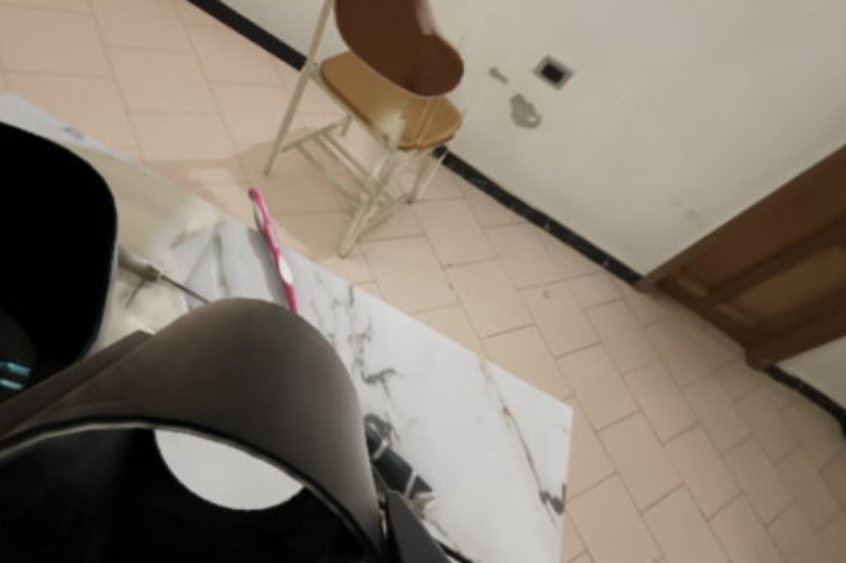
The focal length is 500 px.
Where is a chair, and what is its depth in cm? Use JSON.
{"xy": [367, 84], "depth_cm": 158.3}
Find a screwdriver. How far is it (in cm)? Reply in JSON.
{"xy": [145, 266], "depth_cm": 39.1}
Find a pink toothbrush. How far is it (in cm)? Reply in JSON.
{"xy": [269, 241], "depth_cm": 45.9}
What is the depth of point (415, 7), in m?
1.202
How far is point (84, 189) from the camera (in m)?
0.276
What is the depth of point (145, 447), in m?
0.169
